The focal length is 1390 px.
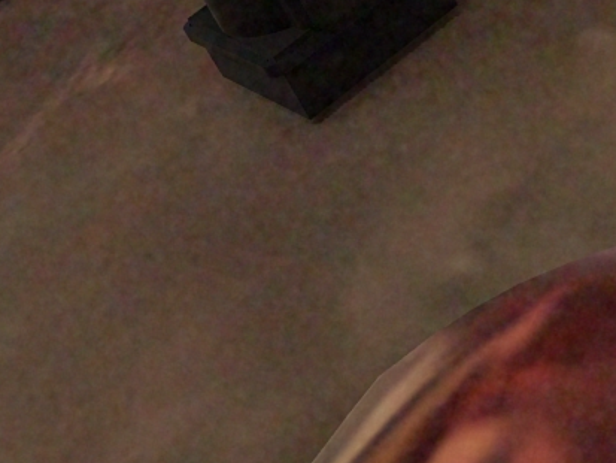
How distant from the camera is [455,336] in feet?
0.898

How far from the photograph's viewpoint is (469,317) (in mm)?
279

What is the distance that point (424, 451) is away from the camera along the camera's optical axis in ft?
0.782

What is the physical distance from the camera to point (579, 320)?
9.54 inches

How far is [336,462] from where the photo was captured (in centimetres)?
27.2

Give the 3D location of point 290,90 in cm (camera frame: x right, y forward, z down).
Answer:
(-0.5, 40.6, -4.0)

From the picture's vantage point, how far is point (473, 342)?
26.1cm

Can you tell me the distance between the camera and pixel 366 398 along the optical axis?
0.286 m

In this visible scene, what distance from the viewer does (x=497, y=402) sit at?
0.767 ft

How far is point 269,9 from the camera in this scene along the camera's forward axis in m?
0.405
